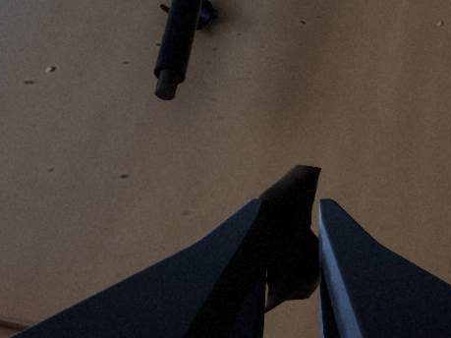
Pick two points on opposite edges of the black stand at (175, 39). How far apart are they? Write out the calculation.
Actual size ≈ 1.5 cm
Edges: (162, 36), (192, 44)
Size in pixels = √((192 - 162)² + (44 - 36)²) = 31 px
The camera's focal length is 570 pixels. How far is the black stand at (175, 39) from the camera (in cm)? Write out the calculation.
Distance from the camera = focal length · actual size / size in pixels = 570 · 1.5 / 31 = 27.6 cm
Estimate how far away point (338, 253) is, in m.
0.079
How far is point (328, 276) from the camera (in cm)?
8.8
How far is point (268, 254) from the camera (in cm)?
11.7
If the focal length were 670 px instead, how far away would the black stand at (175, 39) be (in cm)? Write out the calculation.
Distance from the camera = focal length · actual size / size in pixels = 670 · 1.5 / 31 = 32.4 cm
